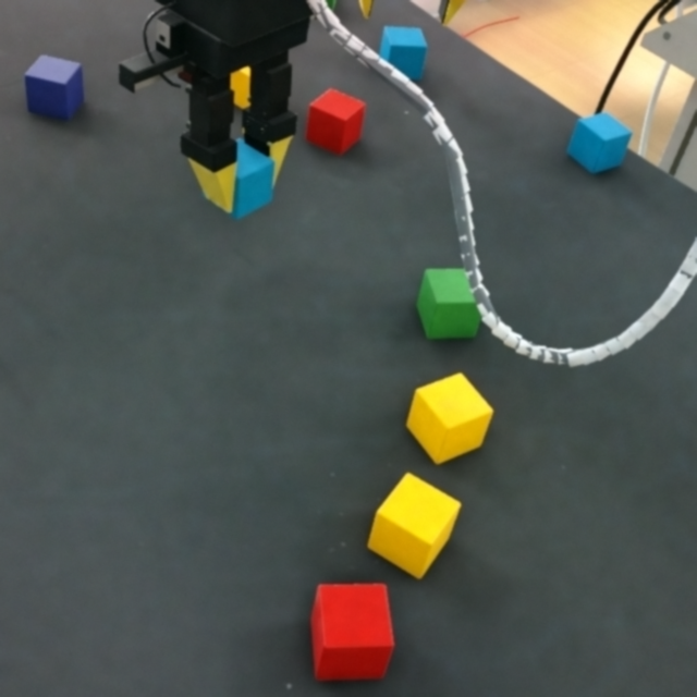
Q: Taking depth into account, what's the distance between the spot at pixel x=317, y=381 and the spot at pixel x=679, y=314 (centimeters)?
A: 24.9 cm
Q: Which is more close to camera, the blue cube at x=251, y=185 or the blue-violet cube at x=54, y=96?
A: the blue cube
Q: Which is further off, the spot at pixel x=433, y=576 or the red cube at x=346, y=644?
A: the spot at pixel x=433, y=576
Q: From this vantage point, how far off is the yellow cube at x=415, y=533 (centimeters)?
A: 45.8 cm
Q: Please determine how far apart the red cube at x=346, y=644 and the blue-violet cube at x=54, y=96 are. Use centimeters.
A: 45.1 cm
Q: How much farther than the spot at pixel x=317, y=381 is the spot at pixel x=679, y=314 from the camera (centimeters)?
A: 8.4 cm
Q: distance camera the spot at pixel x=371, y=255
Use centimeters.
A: 64.1 cm
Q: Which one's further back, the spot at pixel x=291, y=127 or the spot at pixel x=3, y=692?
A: the spot at pixel x=291, y=127
